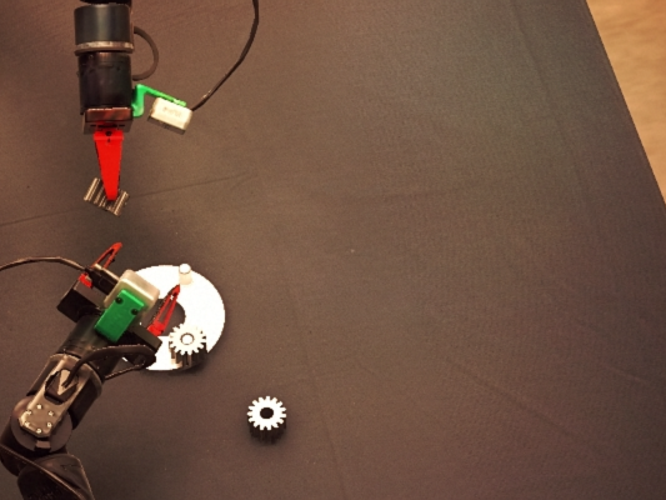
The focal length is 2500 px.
depth at the planetary gear located at (x=200, y=340) (cm)	274
the spot at pixel (x=485, y=230) depth (cm)	286
depth of the spot at pixel (x=215, y=391) (cm)	274
